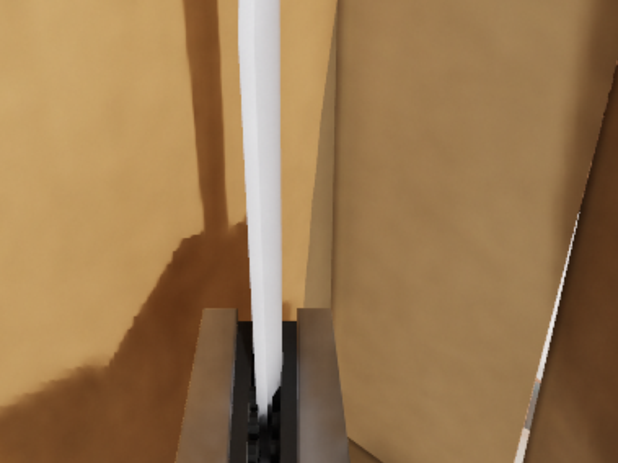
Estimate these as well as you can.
### how much further is the spot at pixel (x=292, y=233) than the spot at pixel (x=607, y=75) from the cam
1. 40 millimetres 2. 59 millimetres 3. 87 millimetres 4. 127 millimetres
1

### farther from camera: the spot at pixel (x=305, y=59) or the spot at pixel (x=328, y=432)?
1. the spot at pixel (x=328, y=432) 2. the spot at pixel (x=305, y=59)
2

### What's the straight distance from the spot at pixel (x=607, y=75) over to the spot at pixel (x=398, y=41)?
1. 54 millimetres 2. 87 millimetres 3. 33 millimetres
3

### Taking 70 millimetres as the threshold, is the spot at pixel (x=398, y=41) beyond it from the camera?
1. No 2. Yes
2

### From this vantage point, how far off is the spot at pixel (x=235, y=98)?
1. 307 millimetres 2. 206 millimetres 3. 93 millimetres 4. 138 millimetres
4

### What's the camera's distance to the spot at pixel (x=48, y=426)?
1. 52 millimetres 2. 84 millimetres 3. 136 millimetres 4. 219 millimetres
3

### I need the actual distance from the spot at pixel (x=235, y=98) to the spot at pixel (x=48, y=426), not the on-screen one.
1. 56 millimetres 2. 91 millimetres 3. 34 millimetres
1

